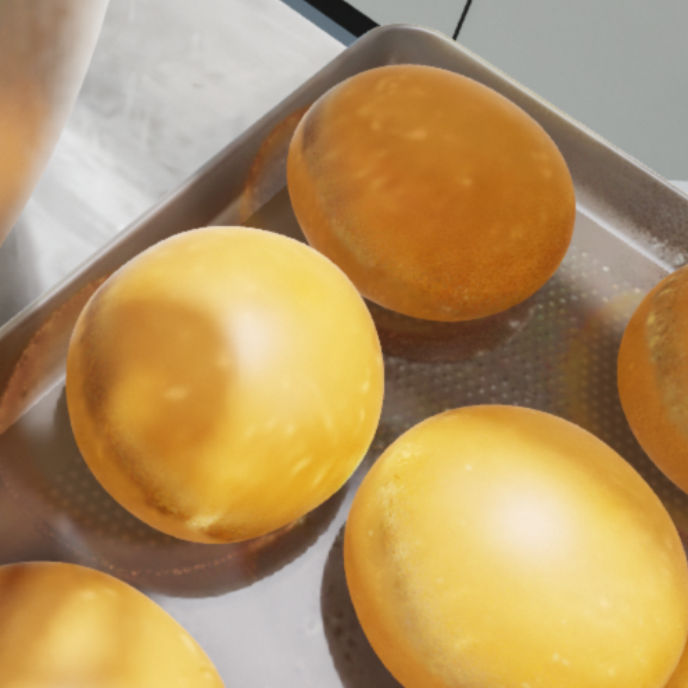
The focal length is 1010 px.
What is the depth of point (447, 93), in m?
0.344
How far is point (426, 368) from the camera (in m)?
0.363
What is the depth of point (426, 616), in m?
0.267
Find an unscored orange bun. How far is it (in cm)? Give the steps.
Position in the image: (364, 193)
Opposite edges: (327, 91), (534, 292)
Size in the image = sqrt((534 - 327)^2 + (292 - 91)^2) = 289 px
Physical size ≈ 10.1 cm
Depth = focal length * physical size / size in the image = 1010 * 10.1 / 289 = 35.3 cm
